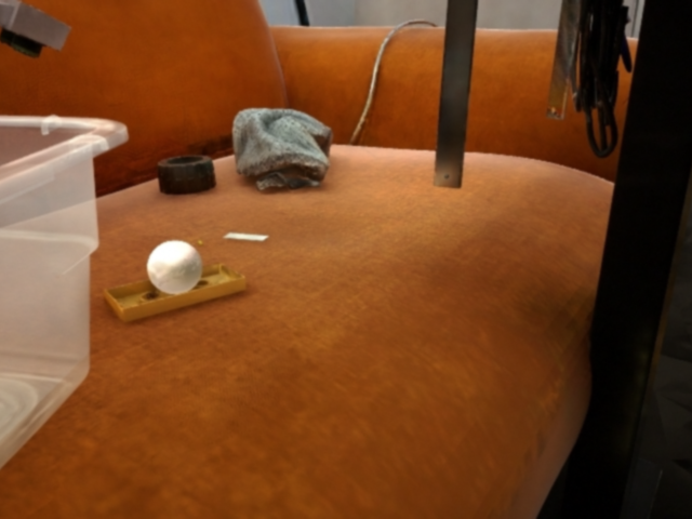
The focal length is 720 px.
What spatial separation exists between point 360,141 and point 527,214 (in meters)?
0.401

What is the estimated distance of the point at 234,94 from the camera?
3.186 ft

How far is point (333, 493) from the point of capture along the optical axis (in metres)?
0.343

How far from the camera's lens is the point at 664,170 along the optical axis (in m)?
0.507

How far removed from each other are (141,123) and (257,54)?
24.8 cm

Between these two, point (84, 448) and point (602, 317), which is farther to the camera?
point (602, 317)

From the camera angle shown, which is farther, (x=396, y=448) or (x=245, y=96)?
(x=245, y=96)

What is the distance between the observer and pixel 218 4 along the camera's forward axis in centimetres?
96.8

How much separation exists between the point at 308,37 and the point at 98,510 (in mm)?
937

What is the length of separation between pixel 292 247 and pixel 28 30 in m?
0.254

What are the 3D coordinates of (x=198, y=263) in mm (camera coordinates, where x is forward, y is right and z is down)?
(490, -100, 3)

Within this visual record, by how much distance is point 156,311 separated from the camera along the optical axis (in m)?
0.472

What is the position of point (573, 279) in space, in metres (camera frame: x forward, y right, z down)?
(0.625, 0.200, 0.018)

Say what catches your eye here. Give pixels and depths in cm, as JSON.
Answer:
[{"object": "black ridged cylinder", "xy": [194, 177], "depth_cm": 76.6}, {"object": "grey cloth", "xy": [292, 154], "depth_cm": 75.7}, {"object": "shallow rectangular tray", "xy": [216, 278], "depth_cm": 52.8}, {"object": "white ball", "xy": [177, 267], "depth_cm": 47.9}]

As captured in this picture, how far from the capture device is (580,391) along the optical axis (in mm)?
557

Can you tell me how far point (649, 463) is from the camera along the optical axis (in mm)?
940

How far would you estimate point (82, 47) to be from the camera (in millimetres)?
783

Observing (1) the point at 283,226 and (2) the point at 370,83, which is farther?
(2) the point at 370,83
